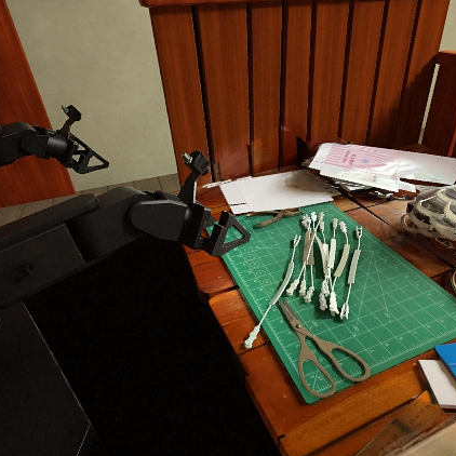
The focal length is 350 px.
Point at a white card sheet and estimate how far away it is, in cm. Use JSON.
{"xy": [311, 191], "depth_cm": 87.0}
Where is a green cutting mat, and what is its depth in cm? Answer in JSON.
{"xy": [398, 320], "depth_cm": 52.4}
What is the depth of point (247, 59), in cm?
83.9
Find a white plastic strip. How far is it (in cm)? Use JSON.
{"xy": [282, 286], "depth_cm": 58.2}
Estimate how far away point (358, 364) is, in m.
0.47
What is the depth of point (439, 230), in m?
0.63
